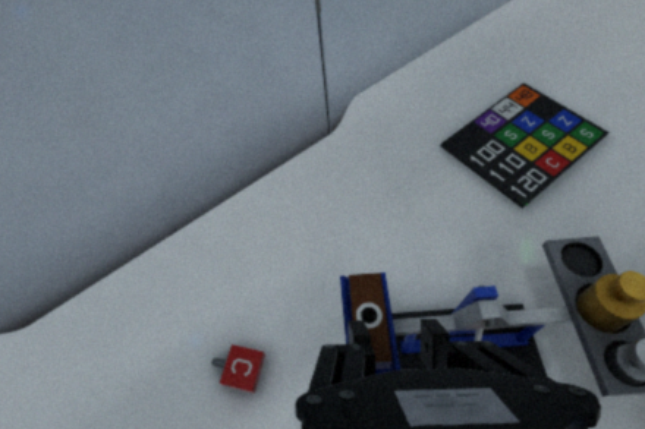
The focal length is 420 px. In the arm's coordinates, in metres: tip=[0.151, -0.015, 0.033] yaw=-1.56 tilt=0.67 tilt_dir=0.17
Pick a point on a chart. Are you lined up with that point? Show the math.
Chart: pixel (548, 135)
Spot straight below the gripper: (388, 353)
Error right in the picture ~ 0.177 m
Error up in the picture ~ 0.197 m
Picture right, in the arm's axes = (cos(yaw), sin(yaw)) = (cos(-1.56), sin(-1.56)) = (0.011, -1.000)
Picture up, in the arm's axes = (-sin(yaw), cos(yaw)) = (1.000, 0.011)
Move = error right * picture right + error up * picture up = 0.177 * (0.011, -1.000) + 0.197 * (1.000, 0.011) = (0.199, -0.175) m
New position = tip + move = (0.151, -0.015) + (0.199, -0.175) = (0.350, -0.190) m
Distance to move = sqrt(0.199**2 + (-0.175)**2) = 0.265 m
Lined up (within 0.02 m)? 0.265 >= 0.02, so no
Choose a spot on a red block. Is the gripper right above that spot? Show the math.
Red block: pixel (247, 368)
Spot straight below the gripper: (388, 353)
Error right in the picture ~ -0.091 m
Error up in the picture ~ 0.011 m (measured in the arm's xy plane; from this camera angle, the point appears below the landing spot)
Picture right, in the arm's axes = (cos(yaw), sin(yaw)) = (cos(-1.56), sin(-1.56)) = (0.011, -1.000)
Picture up, in the arm's axes = (-sin(yaw), cos(yaw)) = (1.000, 0.011)
Move = error right * picture right + error up * picture up = -0.091 * (0.011, -1.000) + 0.011 * (1.000, 0.011) = (0.010, 0.091) m
New position = tip + move = (0.151, -0.015) + (0.010, 0.091) = (0.161, 0.076) m
Distance to move = sqrt(0.010**2 + 0.091**2) = 0.092 m
Lined up (within 0.02 m)? 0.092 >= 0.02, so no
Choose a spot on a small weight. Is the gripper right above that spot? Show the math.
Small weight: pixel (628, 363)
Spot straight below the gripper: (388, 353)
Error right in the picture ~ 0.118 m
Error up in the picture ~ -0.009 m
Picture right, in the arm's axes = (cos(yaw), sin(yaw)) = (cos(-1.56), sin(-1.56)) = (0.011, -1.000)
Picture up, in the arm's axes = (-sin(yaw), cos(yaw)) = (1.000, 0.011)
Move = error right * picture right + error up * picture up = 0.118 * (0.011, -1.000) + (-0.009) * (1.000, 0.011) = (-0.008, -0.118) m
New position = tip + move = (0.151, -0.015) + (-0.008, -0.118) = (0.143, -0.133) m
Distance to move = sqrt((-0.008)**2 + (-0.118)**2) = 0.118 m
Lined up (within 0.02 m)? 0.118 >= 0.02, so no
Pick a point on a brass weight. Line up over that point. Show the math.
Brass weight: pixel (631, 287)
Spot straight below the gripper: (388, 353)
Error right in the picture ~ 0.118 m
Error up in the picture ~ 0.020 m
Picture right, in the arm's axes = (cos(yaw), sin(yaw)) = (cos(-1.56), sin(-1.56)) = (0.011, -1.000)
Picture up, in the arm's axes = (-sin(yaw), cos(yaw)) = (1.000, 0.011)
Move = error right * picture right + error up * picture up = 0.118 * (0.011, -1.000) + 0.020 * (1.000, 0.011) = (0.021, -0.118) m
New position = tip + move = (0.151, -0.015) + (0.021, -0.118) = (0.172, -0.133) m
Distance to move = sqrt(0.021**2 + (-0.118)**2) = 0.120 m
Lined up to begin with (within 0.02 m)? 0.120 >= 0.02, so no
